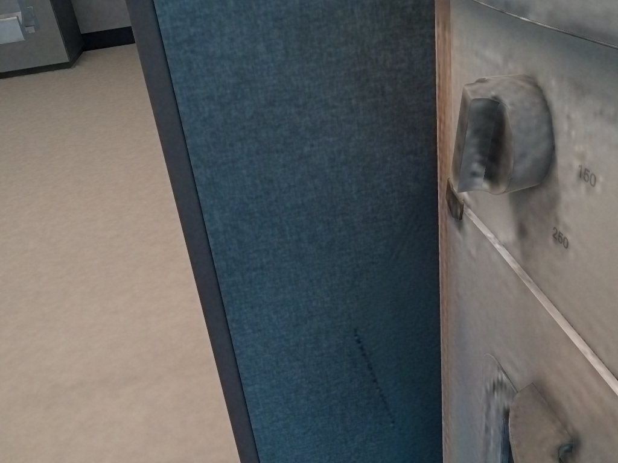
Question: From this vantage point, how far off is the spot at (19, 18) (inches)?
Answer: 7.0 in

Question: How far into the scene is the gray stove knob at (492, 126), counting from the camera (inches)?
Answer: 7.5 in

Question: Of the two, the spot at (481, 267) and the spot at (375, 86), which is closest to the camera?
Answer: the spot at (481, 267)

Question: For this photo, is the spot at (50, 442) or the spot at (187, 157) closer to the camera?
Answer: the spot at (187, 157)

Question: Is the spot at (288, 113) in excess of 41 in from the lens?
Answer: no

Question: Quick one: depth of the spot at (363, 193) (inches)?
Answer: 18.6 in

